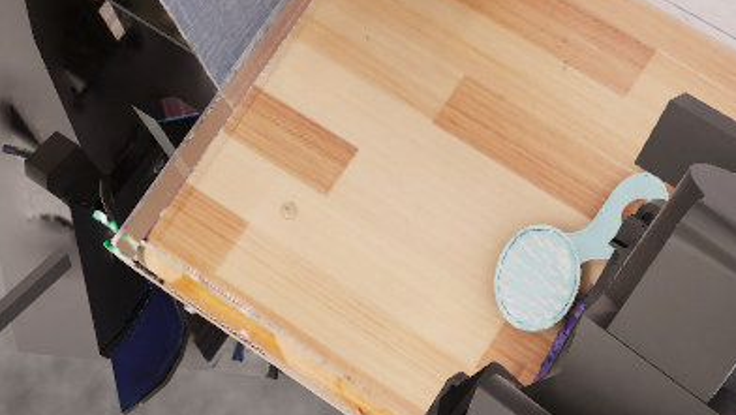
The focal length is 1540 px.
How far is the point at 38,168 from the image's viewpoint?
1073mm

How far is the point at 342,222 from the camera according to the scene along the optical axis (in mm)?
766

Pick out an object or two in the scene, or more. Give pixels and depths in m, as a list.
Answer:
- light blue hairbrush (545, 286): 0.726 m

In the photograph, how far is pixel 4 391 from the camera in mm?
1323

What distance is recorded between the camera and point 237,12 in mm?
740

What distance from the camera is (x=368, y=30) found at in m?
0.791

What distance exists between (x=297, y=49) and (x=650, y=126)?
183 millimetres

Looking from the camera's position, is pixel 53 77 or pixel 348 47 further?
pixel 53 77

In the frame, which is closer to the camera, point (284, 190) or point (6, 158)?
point (284, 190)

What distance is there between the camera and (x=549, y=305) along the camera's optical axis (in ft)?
2.393

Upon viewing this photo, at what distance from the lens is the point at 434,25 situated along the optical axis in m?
0.787

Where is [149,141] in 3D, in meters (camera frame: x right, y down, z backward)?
(-0.167, -0.050, -1.177)

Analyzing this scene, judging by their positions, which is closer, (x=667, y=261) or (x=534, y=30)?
(x=667, y=261)

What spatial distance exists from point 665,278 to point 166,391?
3.008ft

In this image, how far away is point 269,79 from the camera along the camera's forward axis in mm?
791

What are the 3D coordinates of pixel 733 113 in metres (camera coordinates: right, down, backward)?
(0.178, -0.046, -0.753)

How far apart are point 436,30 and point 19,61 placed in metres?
0.712

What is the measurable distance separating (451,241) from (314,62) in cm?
11.9
